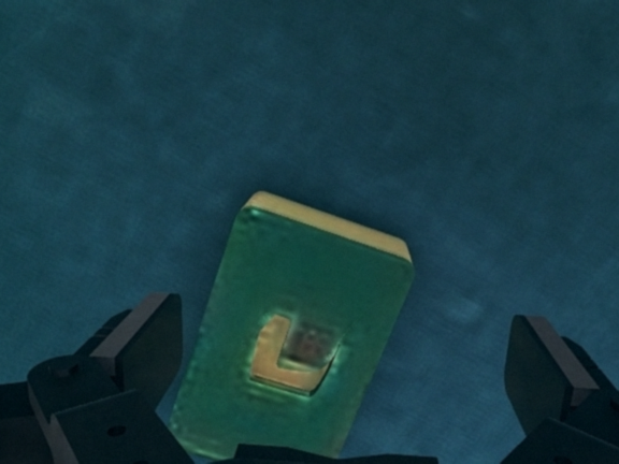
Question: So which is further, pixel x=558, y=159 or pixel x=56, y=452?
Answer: pixel x=558, y=159

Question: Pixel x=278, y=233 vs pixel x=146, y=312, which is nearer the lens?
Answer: pixel x=146, y=312

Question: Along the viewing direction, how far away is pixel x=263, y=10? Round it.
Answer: 0.22m

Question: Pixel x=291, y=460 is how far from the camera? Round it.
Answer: 0.08m

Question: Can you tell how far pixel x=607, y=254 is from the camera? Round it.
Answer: 0.24m

